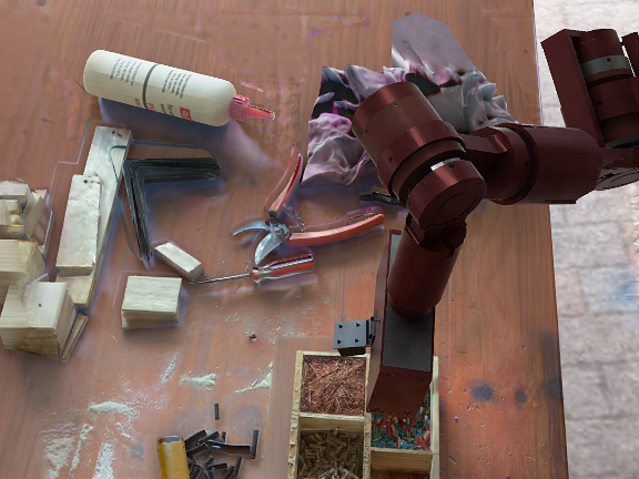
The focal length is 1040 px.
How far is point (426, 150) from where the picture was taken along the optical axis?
28.84 inches

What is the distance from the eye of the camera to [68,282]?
1162mm

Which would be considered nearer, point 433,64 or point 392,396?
point 392,396

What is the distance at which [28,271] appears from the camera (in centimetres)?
114.1

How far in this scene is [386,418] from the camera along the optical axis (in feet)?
3.397

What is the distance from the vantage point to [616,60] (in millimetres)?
945

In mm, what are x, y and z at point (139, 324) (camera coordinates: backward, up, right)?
(-1137, -92, -196)

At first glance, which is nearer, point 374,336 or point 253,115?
point 374,336

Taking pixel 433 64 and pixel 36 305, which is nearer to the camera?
pixel 36 305

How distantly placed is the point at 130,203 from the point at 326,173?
0.231 m

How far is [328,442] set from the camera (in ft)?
3.308

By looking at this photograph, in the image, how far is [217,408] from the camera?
3.533 ft

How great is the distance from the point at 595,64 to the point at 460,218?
272 mm

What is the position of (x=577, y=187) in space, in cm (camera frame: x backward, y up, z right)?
(-85.8, 4.3, 21.4)

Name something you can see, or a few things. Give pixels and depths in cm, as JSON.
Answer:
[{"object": "pruning shears", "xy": [282, 231], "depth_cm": 119.1}, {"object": "light wood block", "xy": [158, 308], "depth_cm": 113.6}, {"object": "wooden compartment box", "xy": [377, 466], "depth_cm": 101.1}, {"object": "white glue bottle", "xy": [135, 90], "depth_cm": 128.3}]

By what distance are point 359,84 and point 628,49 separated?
0.392m

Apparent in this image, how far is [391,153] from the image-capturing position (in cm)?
74.1

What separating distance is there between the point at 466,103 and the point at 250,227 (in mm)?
296
